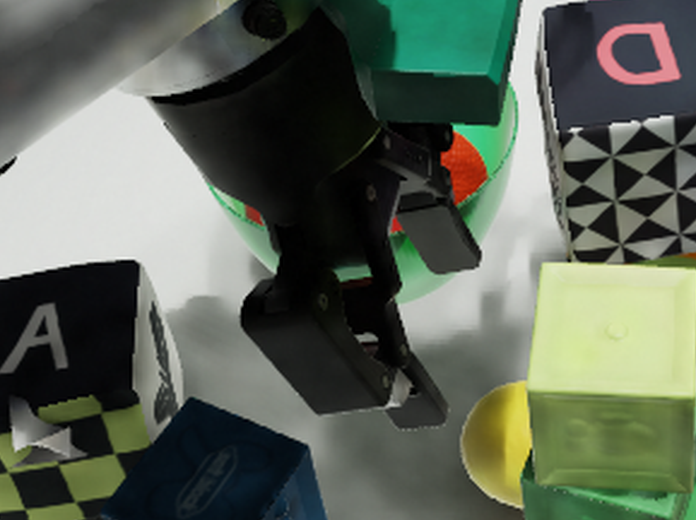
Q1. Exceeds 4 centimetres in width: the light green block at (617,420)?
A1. Yes.

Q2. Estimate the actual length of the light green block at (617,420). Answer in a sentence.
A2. The span of the light green block at (617,420) along its longest direction is 7.5 centimetres.

